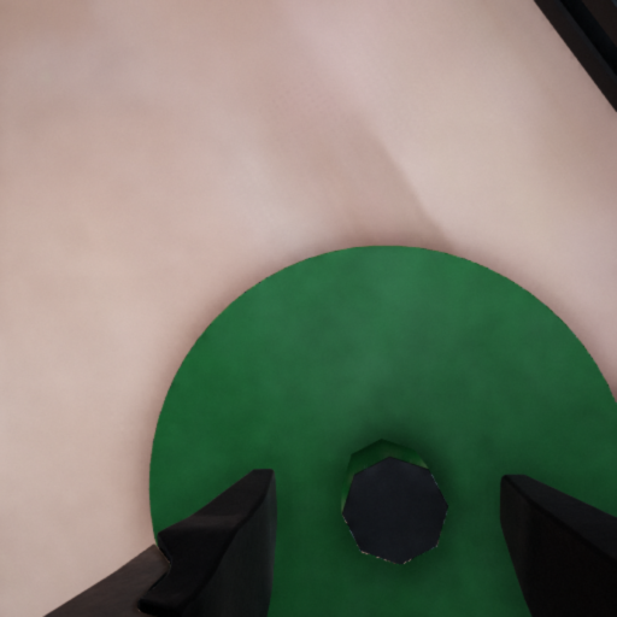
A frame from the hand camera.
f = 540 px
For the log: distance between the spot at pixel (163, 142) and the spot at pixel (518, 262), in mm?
93 mm.
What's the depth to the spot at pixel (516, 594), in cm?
11.4 cm.
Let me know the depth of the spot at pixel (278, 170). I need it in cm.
13.3 cm.
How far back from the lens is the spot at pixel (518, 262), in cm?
12.8 cm.
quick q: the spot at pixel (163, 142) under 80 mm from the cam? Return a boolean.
False
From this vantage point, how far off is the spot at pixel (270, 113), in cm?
13.5 cm.
